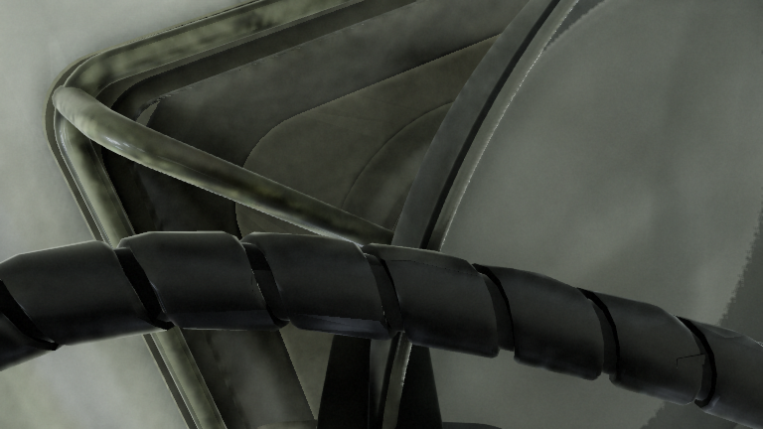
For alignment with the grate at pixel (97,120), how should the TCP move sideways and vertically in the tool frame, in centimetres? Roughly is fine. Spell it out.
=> Left five centimetres / up five centimetres.
